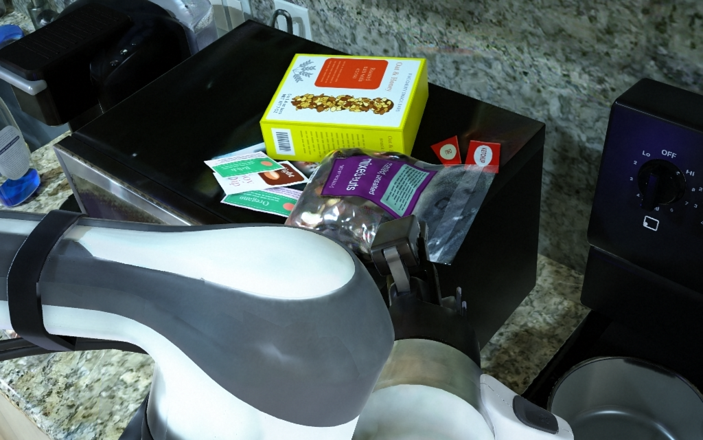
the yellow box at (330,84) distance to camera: 35.8 inches
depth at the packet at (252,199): 33.7 inches
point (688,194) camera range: 32.3 inches
